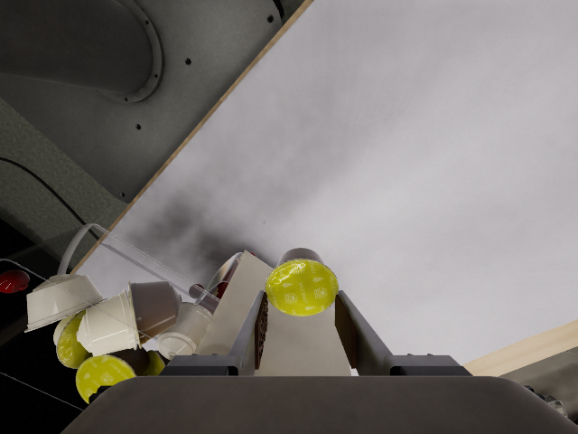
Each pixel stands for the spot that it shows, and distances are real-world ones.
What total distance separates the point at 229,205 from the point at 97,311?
0.158 meters

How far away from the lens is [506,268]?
28.8 cm

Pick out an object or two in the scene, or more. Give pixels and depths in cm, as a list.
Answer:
- coffee capsule [312, 282]: 16.1 cm

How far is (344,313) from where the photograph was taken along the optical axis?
140 mm

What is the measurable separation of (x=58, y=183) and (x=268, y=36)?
3.759ft

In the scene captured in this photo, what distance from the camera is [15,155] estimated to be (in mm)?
974

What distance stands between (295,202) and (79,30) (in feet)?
1.248

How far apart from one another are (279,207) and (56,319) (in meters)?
0.217

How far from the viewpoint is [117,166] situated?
566 millimetres

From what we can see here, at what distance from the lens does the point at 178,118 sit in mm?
513

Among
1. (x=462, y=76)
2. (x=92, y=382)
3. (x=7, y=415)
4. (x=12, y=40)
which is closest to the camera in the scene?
(x=92, y=382)

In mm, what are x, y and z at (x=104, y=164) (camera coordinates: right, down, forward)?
(-456, -130, 566)

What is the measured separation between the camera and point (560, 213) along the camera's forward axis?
258 mm

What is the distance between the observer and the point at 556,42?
0.203 metres

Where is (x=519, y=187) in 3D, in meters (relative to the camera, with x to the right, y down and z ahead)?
(0.252, -0.032, 0.251)

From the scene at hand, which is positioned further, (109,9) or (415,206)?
(109,9)

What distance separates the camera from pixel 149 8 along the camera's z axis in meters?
0.442

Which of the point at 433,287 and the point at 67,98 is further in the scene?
the point at 67,98
